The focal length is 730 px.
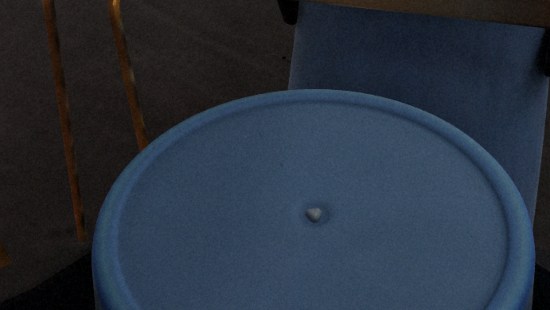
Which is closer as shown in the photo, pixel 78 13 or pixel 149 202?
pixel 149 202

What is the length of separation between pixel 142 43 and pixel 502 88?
0.983 ft

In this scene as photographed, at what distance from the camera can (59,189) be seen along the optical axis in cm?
33.2

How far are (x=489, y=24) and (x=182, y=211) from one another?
0.279 ft

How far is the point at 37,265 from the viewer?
0.319 ft

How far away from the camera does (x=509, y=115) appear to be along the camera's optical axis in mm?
164

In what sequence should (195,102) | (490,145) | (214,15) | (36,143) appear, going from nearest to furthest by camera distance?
(490,145)
(36,143)
(195,102)
(214,15)

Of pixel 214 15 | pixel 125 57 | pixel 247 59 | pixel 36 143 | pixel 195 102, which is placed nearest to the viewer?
pixel 125 57

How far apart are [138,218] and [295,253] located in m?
0.021

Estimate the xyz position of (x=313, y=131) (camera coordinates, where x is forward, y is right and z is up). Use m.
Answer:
(0.107, 0.006, 0.004)

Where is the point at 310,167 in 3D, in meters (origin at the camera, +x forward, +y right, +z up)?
(0.100, 0.005, -0.002)

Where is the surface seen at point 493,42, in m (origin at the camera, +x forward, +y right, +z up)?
(0.151, 0.046, 0.024)

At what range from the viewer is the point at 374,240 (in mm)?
90

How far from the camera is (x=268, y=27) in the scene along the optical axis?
0.438 meters

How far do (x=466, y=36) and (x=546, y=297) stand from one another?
0.225ft

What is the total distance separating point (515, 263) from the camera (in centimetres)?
8.5

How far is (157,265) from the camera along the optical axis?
8.8 cm

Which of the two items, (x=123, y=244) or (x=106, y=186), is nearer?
(x=123, y=244)

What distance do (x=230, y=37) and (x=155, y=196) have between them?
13.38 inches

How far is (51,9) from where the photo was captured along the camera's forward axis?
18.6 centimetres

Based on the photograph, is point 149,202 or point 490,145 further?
point 490,145

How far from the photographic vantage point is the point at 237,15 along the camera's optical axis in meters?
0.449

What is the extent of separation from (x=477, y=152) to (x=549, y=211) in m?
0.236
